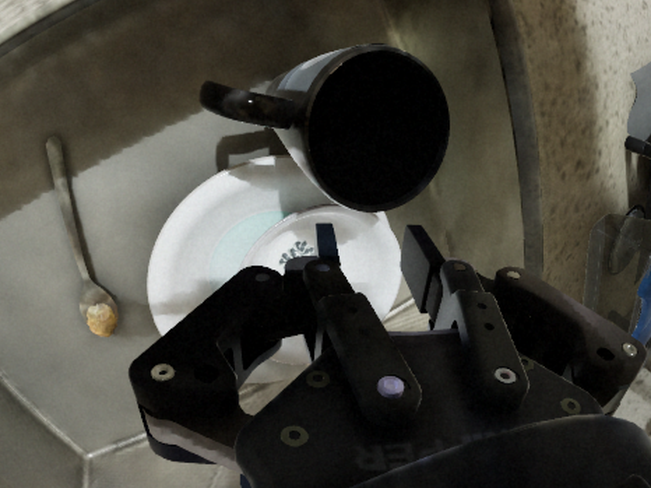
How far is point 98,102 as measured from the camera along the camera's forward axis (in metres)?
0.27

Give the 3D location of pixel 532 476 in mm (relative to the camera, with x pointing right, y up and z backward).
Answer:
(23, -26, -36)

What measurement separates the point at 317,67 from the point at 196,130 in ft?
0.55

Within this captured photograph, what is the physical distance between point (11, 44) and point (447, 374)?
208mm

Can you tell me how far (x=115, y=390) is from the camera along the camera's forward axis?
0.39 meters

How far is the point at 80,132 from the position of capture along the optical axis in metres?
0.28

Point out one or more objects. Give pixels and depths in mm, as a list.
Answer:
- black mug (337, 133): 310 mm

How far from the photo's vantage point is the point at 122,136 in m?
0.29

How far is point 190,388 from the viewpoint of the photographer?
0.07 metres

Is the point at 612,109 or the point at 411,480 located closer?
the point at 411,480

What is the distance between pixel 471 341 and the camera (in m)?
0.09

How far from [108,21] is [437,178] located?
0.35 metres

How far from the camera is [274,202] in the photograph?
0.35m

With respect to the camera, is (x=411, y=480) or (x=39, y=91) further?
(x=39, y=91)

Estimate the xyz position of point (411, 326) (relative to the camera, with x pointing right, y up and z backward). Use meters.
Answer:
(0.100, -0.095, -0.457)

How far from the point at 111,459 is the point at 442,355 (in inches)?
18.98

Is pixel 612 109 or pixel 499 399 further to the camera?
pixel 612 109

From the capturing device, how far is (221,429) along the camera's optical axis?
0.08m
